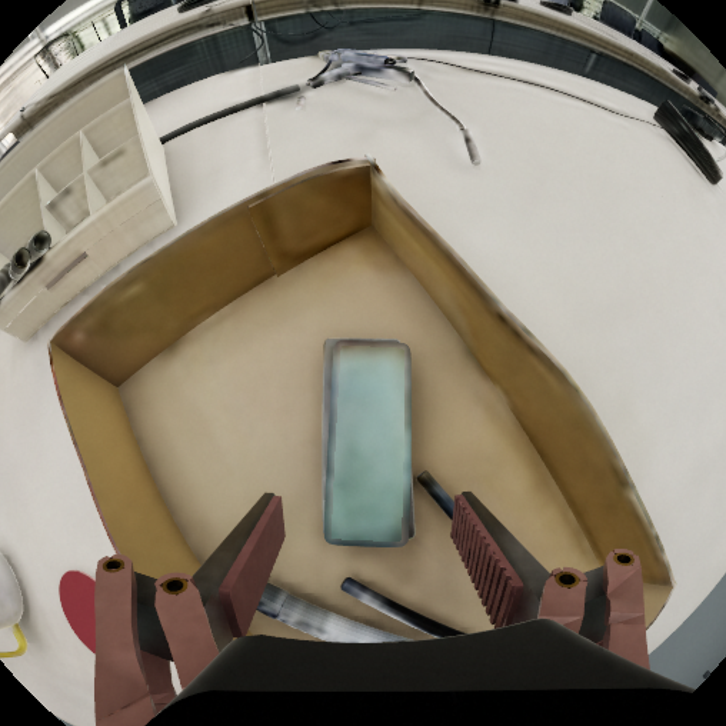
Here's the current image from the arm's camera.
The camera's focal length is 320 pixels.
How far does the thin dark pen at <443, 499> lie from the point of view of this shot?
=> Maybe 7 in.
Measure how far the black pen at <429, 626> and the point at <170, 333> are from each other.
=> About 10 in apart.
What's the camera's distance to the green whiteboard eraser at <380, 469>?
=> The green whiteboard eraser at <380, 469> sits about 6 in away.
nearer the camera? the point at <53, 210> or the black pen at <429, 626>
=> It looks like the black pen at <429, 626> is nearer.
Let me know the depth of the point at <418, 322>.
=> Estimated at 8 in.
